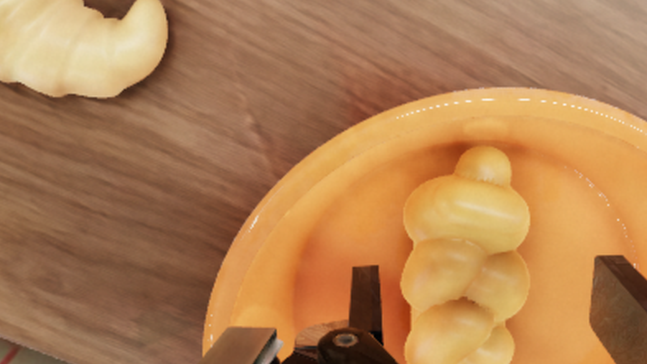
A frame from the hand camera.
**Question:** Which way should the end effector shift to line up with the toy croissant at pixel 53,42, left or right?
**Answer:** Left.

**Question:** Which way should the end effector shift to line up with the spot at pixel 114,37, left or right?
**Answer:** Left.

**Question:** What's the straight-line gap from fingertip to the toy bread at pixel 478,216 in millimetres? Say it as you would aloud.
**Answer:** Twenty millimetres.

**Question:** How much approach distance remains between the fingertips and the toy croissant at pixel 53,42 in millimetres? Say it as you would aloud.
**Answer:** Eighteen millimetres.

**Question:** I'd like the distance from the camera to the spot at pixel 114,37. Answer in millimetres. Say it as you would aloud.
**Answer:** One hundred sixty-seven millimetres.

